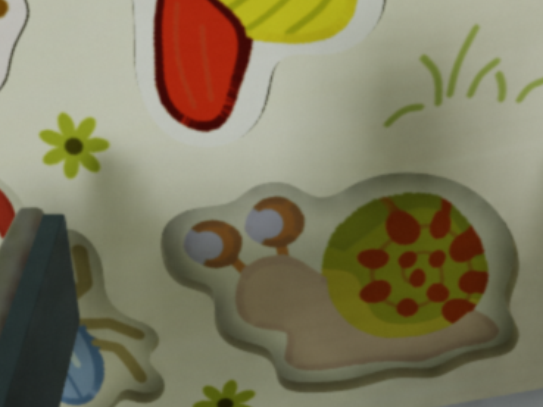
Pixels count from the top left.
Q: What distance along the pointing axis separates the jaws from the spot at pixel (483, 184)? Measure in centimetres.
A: Something like 3.1 centimetres.
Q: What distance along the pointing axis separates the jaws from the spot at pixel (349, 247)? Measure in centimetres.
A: Something like 3.2 centimetres.
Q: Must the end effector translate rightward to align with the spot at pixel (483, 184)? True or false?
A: True
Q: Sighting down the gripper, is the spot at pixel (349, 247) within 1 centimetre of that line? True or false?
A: False
